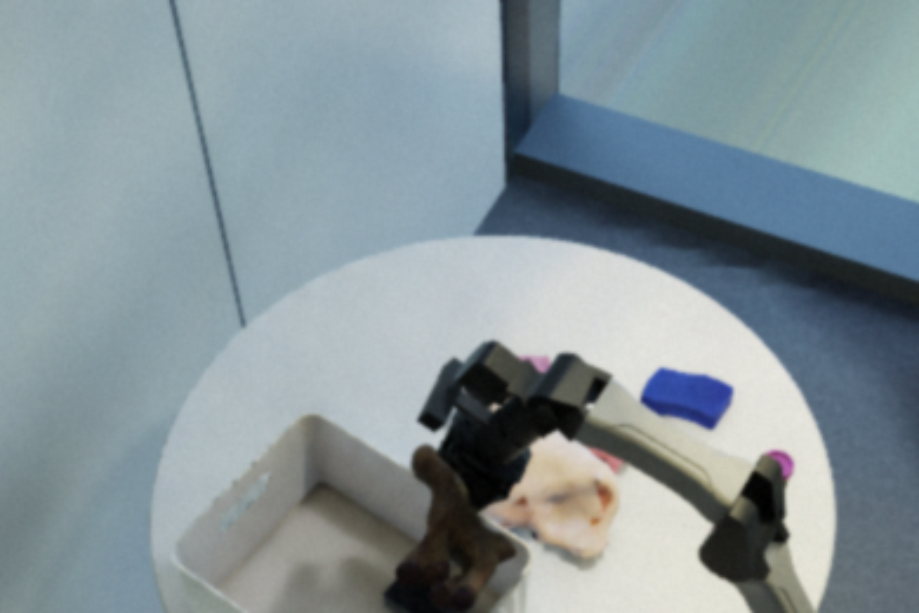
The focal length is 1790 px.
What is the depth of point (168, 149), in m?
2.772
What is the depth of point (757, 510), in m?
1.889
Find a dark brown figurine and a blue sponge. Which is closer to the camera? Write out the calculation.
Dark brown figurine: at (432, 564), depth ~ 211.9 cm
Blue sponge: at (705, 397), depth ~ 244.4 cm
Compare the depths: 211.9 < 244.4
Closer to the camera: dark brown figurine
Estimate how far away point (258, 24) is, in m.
2.868
